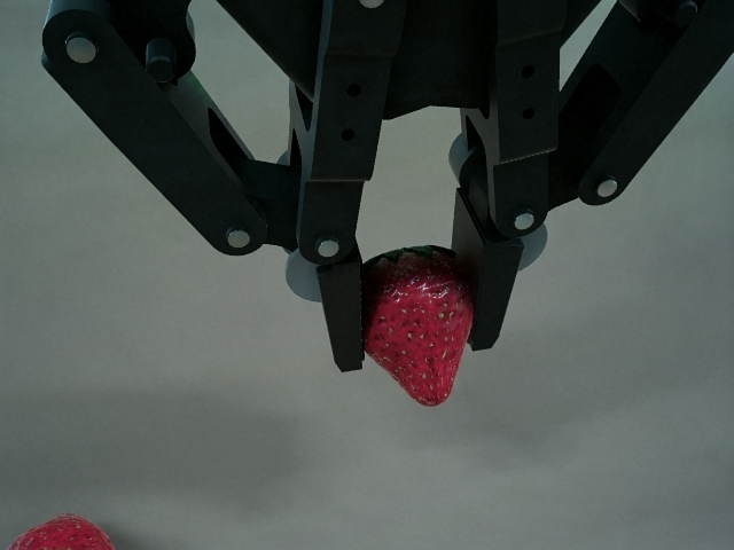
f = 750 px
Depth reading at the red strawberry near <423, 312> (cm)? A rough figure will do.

18

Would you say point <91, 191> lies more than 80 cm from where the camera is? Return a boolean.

false

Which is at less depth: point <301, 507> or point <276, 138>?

point <301, 507>

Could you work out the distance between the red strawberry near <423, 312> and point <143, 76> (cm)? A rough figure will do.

8

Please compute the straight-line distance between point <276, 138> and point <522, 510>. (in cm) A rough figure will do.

22

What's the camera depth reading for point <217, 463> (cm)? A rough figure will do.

24

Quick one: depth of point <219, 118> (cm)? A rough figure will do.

16

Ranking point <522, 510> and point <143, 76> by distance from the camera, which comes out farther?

point <522, 510>

